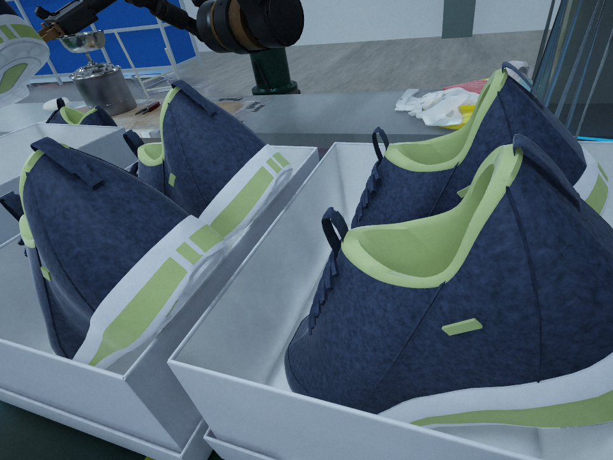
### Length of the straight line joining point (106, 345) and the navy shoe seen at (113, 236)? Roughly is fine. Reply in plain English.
The Euclidean distance from point (106, 345) to the navy shoe seen at (113, 236) measures 9 cm.

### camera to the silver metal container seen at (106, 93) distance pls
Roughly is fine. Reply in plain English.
Judging by eye, the silver metal container seen at (106, 93) is 99 cm from the camera.

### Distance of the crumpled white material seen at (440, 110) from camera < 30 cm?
No.

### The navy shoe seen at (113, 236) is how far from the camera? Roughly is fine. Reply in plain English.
The distance from the camera to the navy shoe seen at (113, 236) comes out to 21 cm.

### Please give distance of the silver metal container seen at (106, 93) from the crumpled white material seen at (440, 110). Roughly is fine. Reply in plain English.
From the silver metal container seen at (106, 93) to the crumpled white material seen at (440, 110) it is 86 cm.

